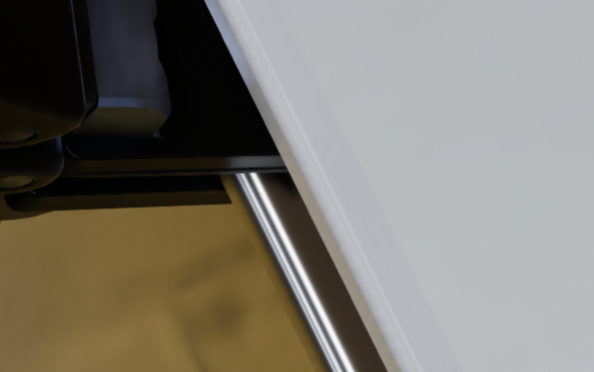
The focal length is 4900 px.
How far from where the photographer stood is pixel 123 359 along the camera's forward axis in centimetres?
131.1

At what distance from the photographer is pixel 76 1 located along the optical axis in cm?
54.1

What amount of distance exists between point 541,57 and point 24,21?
89 mm

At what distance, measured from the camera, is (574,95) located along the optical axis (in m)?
0.446

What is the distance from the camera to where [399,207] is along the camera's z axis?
17.52 inches

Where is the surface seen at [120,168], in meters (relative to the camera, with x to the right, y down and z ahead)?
(-0.020, -0.002, 0.556)

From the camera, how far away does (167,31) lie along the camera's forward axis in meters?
0.558

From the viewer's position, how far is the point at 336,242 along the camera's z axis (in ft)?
1.470

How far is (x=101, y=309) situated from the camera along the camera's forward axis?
1.312m

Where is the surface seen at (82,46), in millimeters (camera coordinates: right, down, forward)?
(-24, -15, 540)

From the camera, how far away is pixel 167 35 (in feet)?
1.832

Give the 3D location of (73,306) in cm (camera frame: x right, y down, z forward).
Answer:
(-6.0, 3.2, 131.2)

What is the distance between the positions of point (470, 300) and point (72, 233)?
34.38 inches

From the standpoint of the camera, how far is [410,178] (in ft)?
1.461

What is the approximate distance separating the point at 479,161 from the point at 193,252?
34.22 inches
